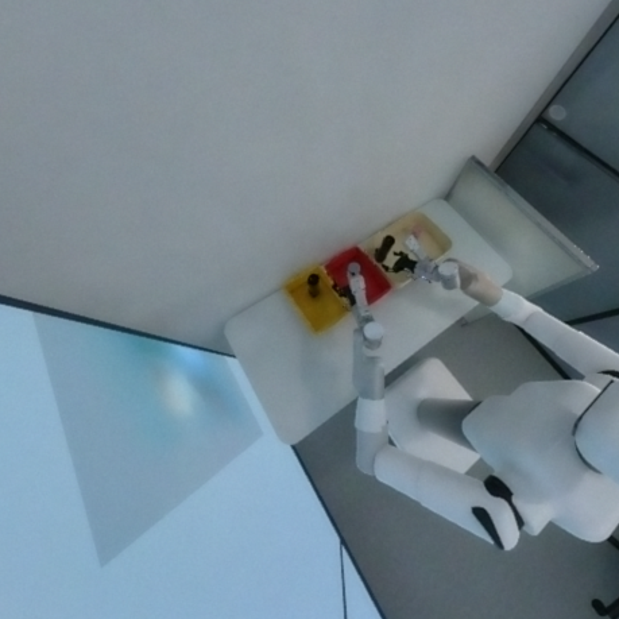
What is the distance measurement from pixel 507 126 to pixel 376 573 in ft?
7.47

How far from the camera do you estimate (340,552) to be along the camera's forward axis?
1.36 metres

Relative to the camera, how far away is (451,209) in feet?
3.65

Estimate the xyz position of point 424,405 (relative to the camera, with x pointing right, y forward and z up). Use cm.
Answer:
(61.5, 128.3, -46.4)

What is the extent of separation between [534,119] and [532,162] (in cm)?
18.4

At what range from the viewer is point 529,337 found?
62.68 inches

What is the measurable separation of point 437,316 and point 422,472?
60.8 cm

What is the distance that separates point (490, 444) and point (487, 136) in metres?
1.14

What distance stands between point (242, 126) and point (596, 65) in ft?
4.09

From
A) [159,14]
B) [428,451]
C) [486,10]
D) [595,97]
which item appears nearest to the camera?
[159,14]

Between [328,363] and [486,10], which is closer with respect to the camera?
[486,10]

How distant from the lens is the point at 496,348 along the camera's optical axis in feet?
5.34

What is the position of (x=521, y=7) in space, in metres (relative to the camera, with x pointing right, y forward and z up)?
(0.495, 0.428, 0.710)

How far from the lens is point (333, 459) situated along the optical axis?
5.235 feet

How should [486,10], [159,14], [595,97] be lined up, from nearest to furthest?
[159,14] → [486,10] → [595,97]

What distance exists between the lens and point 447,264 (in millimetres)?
738

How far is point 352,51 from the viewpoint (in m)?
0.38

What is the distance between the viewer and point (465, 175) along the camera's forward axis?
960mm

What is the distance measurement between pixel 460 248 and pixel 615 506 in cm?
92.8

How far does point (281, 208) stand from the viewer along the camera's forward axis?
64.8 centimetres

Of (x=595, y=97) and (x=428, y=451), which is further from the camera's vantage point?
(x=428, y=451)

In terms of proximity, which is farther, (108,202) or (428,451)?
(428,451)

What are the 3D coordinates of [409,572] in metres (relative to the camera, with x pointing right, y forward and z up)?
(0.559, 1.434, -1.341)
